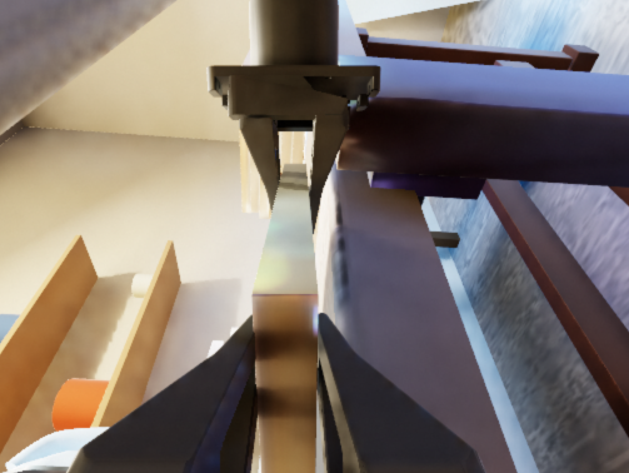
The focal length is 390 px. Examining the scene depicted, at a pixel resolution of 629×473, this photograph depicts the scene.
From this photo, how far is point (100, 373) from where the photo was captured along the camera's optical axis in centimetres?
141.0

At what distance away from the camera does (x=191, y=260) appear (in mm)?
1913

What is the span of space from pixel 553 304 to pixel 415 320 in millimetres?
759

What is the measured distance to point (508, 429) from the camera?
55.13 inches

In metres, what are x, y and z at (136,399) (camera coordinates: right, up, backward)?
(-0.608, -0.560, -1.293)

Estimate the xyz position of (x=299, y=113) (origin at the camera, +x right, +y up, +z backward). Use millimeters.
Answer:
(-9, 71, -232)

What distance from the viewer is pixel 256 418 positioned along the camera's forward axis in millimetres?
118

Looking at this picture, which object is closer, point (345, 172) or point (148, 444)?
point (148, 444)

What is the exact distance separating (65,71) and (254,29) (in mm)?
194

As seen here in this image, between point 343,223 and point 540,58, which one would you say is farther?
point 540,58

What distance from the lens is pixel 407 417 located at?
0.227ft

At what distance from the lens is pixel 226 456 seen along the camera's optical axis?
104 millimetres

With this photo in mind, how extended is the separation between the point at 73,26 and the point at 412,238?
294mm

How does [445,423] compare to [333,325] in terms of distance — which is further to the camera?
[445,423]

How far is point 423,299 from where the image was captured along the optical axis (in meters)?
0.28

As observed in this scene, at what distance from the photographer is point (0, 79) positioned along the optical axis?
2.11 inches

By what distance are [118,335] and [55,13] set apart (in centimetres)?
171.7
